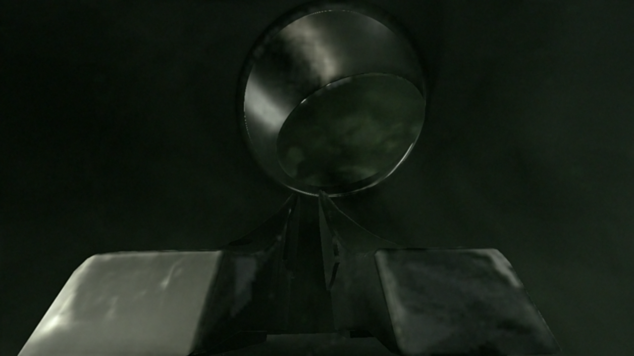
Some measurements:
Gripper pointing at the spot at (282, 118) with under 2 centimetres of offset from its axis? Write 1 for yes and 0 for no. 0
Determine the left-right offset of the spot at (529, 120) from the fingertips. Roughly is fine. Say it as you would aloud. Thirteen centimetres right.
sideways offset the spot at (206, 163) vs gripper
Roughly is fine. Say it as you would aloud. Eight centimetres left.
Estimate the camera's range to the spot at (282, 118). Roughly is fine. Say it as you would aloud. Twenty-one centimetres.
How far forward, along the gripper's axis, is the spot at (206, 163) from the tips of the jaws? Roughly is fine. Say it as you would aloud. Two centimetres.
